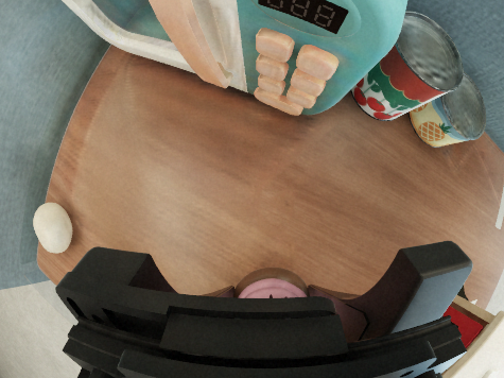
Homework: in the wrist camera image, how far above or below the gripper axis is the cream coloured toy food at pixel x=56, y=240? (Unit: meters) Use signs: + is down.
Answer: -0.017
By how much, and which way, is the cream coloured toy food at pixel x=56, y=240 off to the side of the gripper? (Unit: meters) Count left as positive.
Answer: 0.197
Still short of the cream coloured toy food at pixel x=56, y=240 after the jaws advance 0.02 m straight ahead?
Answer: nope
